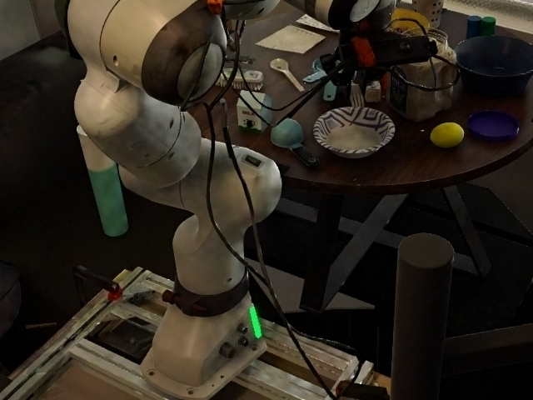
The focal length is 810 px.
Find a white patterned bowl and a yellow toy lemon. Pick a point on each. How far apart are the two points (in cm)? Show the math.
White patterned bowl: at (350, 133), depth ≈ 152.4 cm
Yellow toy lemon: at (439, 136), depth ≈ 144.6 cm
Offset across the image ≈ 15.2 cm
Depth offset = 152.4 − 144.6 = 7.8 cm
Straight-line distance = √(offset across the image² + depth offset²) = √(15.2² + 7.8²) = 17.1 cm
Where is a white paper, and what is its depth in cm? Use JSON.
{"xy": [304, 40], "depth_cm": 185.4}
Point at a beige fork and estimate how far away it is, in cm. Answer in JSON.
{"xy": [354, 90], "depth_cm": 145.2}
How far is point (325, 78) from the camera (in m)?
1.254
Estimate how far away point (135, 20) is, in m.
0.855
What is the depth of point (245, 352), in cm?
134.8
